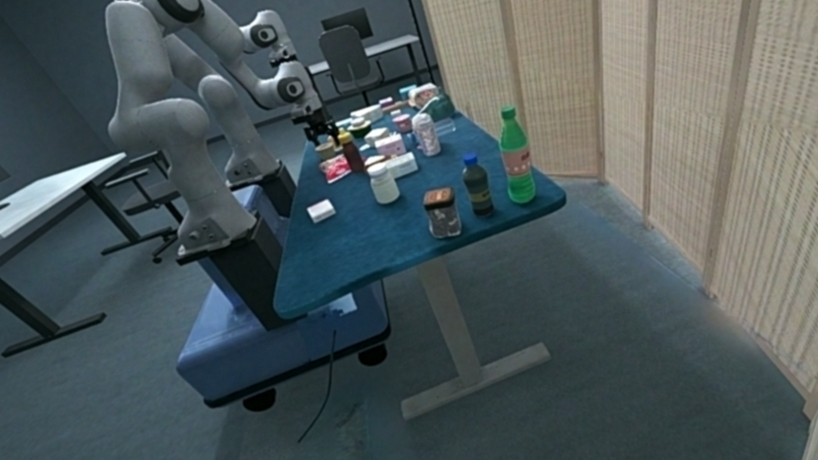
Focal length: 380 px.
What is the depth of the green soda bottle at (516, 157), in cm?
87.6
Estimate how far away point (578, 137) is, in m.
2.207
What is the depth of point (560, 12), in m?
1.870
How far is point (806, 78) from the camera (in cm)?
82.0
